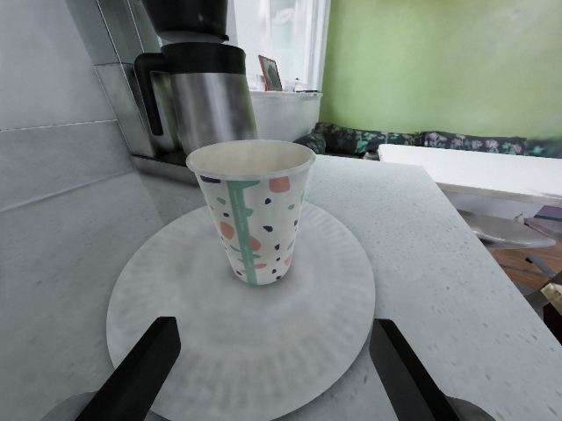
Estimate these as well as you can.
**Question:** what's the forward distance to the steel coffee carafe at <219, 117> from the fingertips along the gripper's axis
Reply in plain English.
**Answer:** 24.8 cm in the pointing direction.

**Question:** what's the forward distance to the white speckled paper cup at <247, 224> from the fingertips along the gripper's axis
Reply in plain English.
**Answer:** 3.1 cm in the pointing direction.

**Question:** what's the forward distance to the spot at <8, 338> from the fingertips along the gripper's axis
Reply in plain English.
**Answer:** 2.1 cm in the pointing direction.

**Question:** what's the forward distance to the spot at <478, 359> from the fingertips along the gripper's axis
Reply in plain English.
**Answer:** 1.0 cm in the pointing direction.

